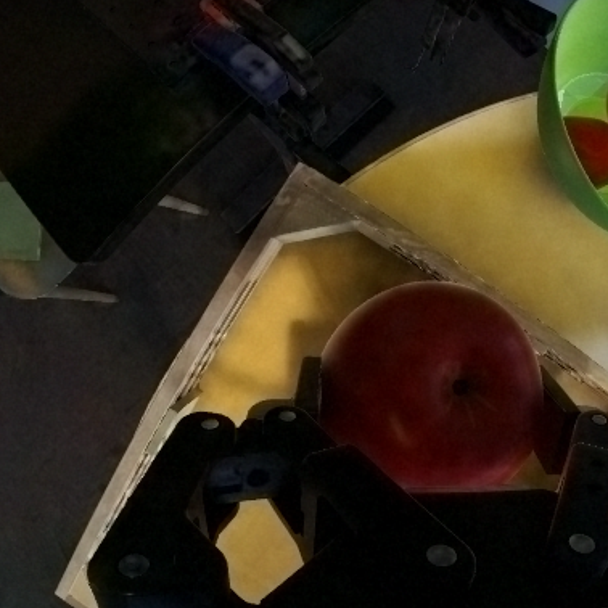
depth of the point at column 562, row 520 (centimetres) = 7.4
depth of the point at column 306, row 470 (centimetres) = 9.7
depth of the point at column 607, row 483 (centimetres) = 8.2
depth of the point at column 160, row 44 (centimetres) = 30.5
